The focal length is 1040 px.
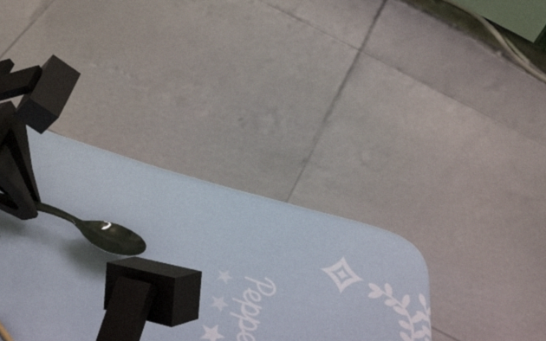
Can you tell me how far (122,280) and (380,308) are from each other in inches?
15.38

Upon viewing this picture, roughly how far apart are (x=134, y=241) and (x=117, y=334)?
0.297 meters

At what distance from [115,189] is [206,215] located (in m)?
0.077

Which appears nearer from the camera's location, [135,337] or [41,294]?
[135,337]

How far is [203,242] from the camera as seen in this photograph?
840mm

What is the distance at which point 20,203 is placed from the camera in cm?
75.2

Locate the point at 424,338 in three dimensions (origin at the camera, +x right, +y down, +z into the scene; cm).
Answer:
(12.3, 13.7, 84.7)

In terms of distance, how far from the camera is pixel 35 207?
2.518 ft

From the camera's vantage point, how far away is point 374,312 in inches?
33.37

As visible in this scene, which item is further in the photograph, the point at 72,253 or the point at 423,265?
the point at 423,265

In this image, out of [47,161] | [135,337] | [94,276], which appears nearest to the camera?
[135,337]

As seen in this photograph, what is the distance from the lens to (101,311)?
77.3cm

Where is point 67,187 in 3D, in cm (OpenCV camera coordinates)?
(-16.5, 1.4, 83.4)

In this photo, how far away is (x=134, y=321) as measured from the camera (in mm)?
489

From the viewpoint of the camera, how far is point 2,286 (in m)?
0.761

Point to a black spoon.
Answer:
(107,240)

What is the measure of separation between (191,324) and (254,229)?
0.366ft

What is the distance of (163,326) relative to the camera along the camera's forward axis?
0.780 metres
